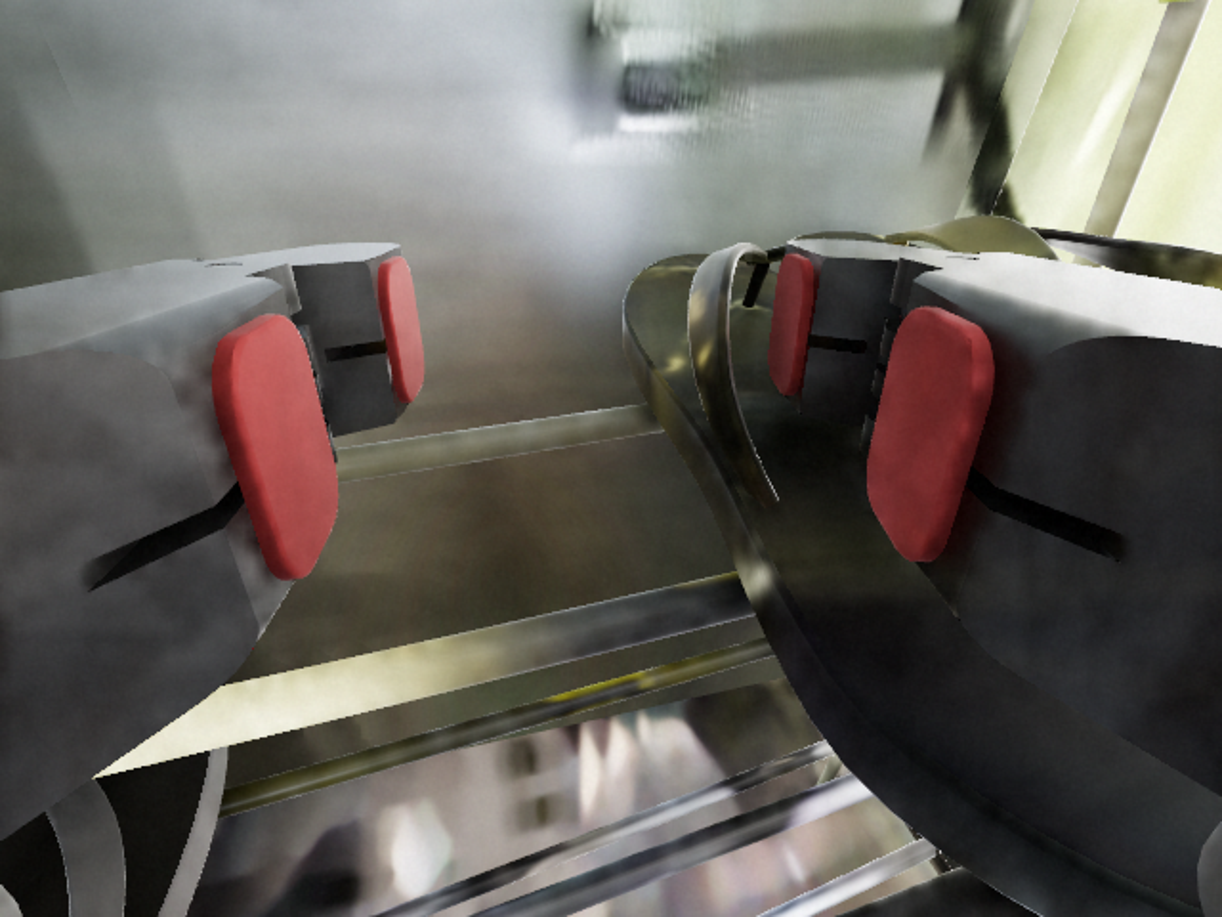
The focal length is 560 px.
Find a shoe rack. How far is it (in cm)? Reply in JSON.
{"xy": [294, 703], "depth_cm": 11.4}
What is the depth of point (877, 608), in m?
0.108
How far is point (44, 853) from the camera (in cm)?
22.2
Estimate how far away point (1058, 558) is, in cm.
6.1
